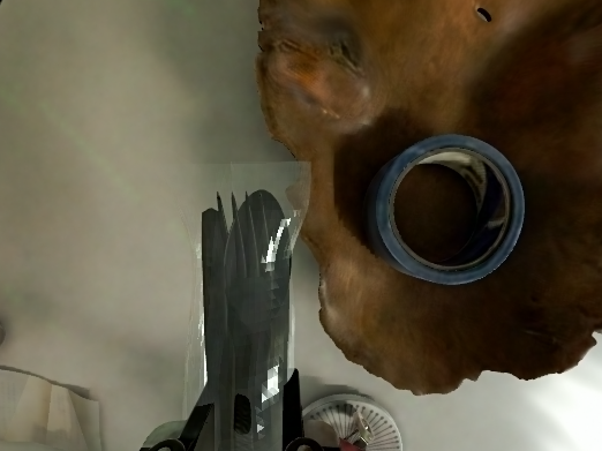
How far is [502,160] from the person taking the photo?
16.6 centimetres

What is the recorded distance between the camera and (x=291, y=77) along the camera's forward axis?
14.9cm

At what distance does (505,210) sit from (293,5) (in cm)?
18.1

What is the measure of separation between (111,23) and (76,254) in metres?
0.18

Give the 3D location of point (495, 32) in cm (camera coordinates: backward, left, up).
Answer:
(-17.1, -12.3, 12.1)

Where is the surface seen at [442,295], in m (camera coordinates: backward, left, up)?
(-0.185, -0.106, -0.055)

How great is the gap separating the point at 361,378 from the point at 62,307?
0.885 feet

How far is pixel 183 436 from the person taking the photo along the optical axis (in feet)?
0.23

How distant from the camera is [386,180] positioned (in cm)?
16.0

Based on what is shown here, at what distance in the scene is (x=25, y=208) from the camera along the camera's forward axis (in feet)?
0.63

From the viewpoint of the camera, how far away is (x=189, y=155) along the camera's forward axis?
0.638ft

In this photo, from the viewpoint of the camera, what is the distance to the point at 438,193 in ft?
0.63

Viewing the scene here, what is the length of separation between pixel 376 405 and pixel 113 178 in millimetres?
294

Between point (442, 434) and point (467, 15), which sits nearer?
point (467, 15)

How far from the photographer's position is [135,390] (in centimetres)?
20.5

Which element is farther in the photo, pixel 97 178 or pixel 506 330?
pixel 97 178

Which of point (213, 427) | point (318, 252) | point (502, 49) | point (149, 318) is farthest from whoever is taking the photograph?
point (149, 318)

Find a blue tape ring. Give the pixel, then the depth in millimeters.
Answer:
[501, 233], 164 millimeters
